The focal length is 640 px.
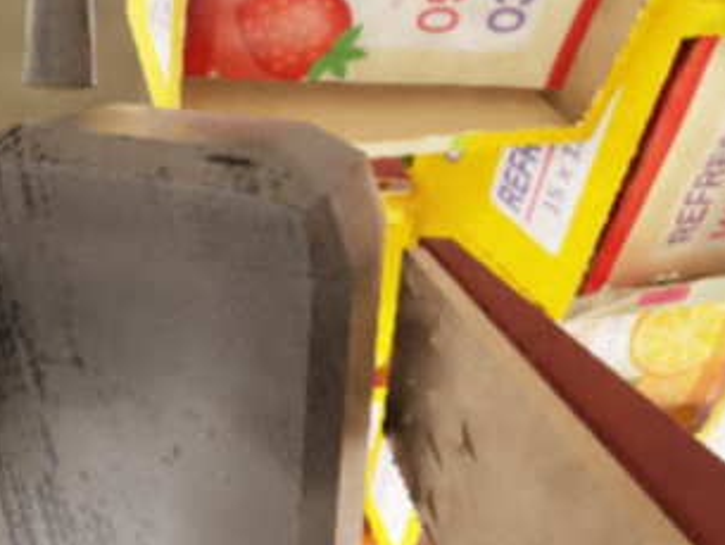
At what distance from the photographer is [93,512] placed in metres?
0.06

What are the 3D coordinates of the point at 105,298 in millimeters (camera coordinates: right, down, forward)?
(-22, 2, 53)

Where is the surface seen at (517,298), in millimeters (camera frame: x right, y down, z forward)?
(12, 2, 58)

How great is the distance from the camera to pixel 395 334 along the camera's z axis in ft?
0.23

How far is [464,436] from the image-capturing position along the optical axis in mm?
54

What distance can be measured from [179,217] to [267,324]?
0.01 metres

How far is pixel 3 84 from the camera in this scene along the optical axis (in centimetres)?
36.6

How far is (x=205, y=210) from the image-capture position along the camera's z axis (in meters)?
0.05

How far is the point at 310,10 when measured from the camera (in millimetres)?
149

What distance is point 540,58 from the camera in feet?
0.59

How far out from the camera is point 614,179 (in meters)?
0.18

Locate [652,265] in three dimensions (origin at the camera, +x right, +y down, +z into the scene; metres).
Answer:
(0.081, -0.005, 0.215)

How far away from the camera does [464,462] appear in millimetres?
55
